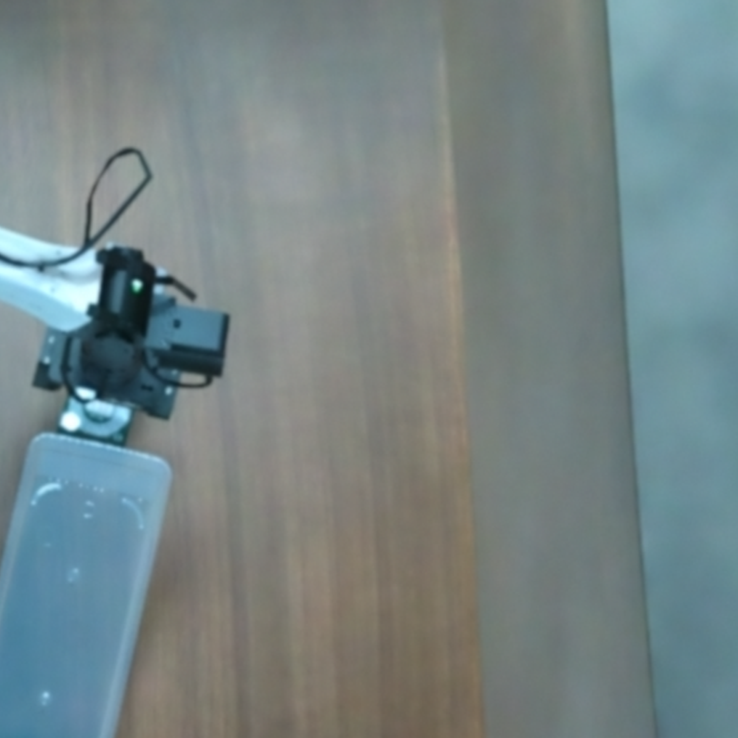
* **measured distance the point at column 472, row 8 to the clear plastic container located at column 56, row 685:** 73 centimeters
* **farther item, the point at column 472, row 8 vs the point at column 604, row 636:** The point at column 472, row 8
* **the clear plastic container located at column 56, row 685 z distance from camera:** 432 centimeters
